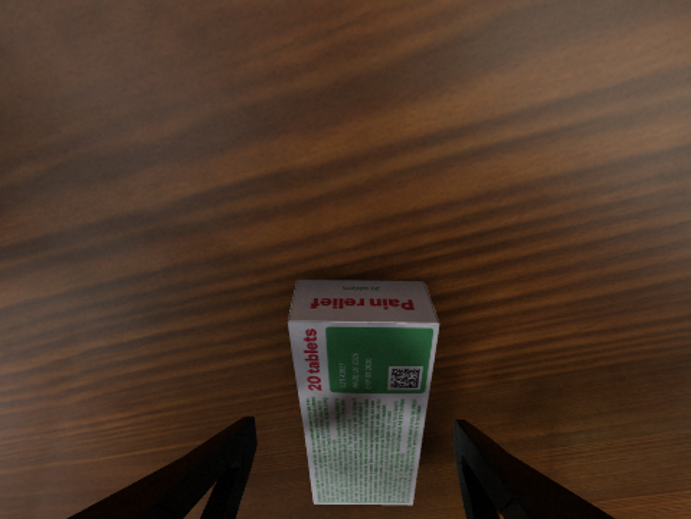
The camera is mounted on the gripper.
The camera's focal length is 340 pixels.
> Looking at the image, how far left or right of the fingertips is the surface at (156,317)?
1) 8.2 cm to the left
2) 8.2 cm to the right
1
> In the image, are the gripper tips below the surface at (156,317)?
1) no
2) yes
2
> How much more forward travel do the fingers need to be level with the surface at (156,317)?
1.3 cm
